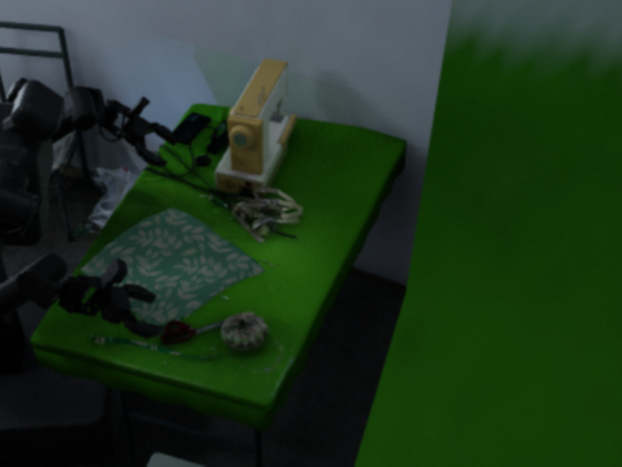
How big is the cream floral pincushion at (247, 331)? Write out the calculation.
True span ≈ 12.8 cm
Edge pixels: (221, 331), (268, 331)
Apparent span = 268 - 221 = 47 px
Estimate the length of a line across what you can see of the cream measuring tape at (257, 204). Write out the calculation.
True span ≈ 18.4 cm
Edge pixels: (242, 225), (290, 197)
Apparent span = √((290 - 242)² + (225 - 197)²) = 56 px
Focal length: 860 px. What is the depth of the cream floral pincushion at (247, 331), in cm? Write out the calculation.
Depth = focal length × true span / apparent span = 860 × 12.8 / 47 = 234.2 cm
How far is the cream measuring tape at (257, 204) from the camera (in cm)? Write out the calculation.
Depth = focal length × true span / apparent span = 860 × 18.4 / 56 = 282.6 cm
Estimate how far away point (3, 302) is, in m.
2.16
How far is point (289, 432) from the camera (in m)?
3.04
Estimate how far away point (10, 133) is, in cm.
222.4
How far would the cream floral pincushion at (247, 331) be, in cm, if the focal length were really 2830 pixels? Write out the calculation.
Depth = focal length × true span / apparent span = 2830 × 12.8 / 47 = 770.7 cm
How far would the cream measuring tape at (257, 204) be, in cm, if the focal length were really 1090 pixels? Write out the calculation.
Depth = focal length × true span / apparent span = 1090 × 18.4 / 56 = 358.1 cm
